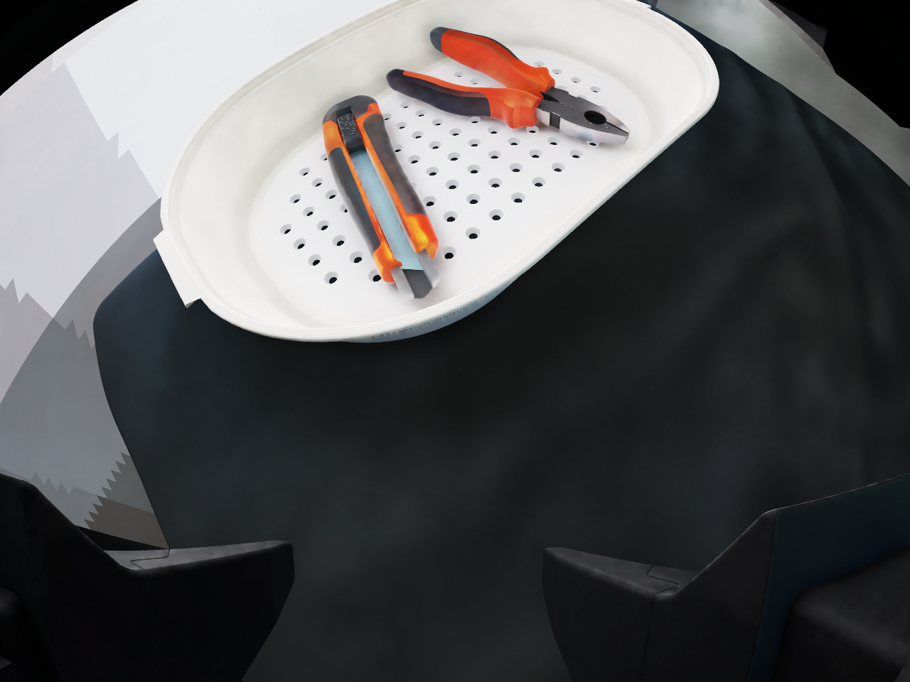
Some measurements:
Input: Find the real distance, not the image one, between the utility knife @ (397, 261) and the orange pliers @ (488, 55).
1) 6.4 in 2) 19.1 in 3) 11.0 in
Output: 1) 6.4 in
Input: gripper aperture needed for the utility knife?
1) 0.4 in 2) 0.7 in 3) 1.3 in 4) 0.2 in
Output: 3) 1.3 in
